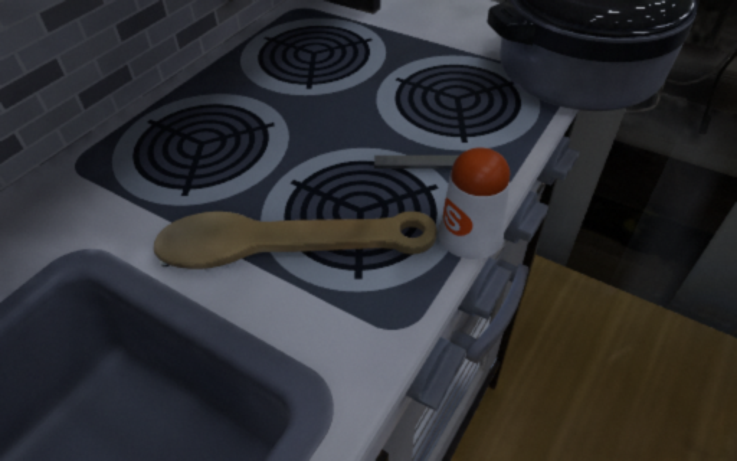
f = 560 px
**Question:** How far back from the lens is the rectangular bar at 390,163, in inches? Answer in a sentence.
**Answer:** I'd say 14.1 in.

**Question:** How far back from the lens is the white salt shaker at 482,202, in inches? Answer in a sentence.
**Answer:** I'd say 11.0 in.

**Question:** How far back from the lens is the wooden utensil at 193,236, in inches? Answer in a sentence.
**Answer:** I'd say 12.5 in.

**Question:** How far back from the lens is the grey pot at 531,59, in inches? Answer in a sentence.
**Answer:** I'd say 15.1 in.

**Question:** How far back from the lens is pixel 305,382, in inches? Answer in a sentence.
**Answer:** I'd say 10.2 in.

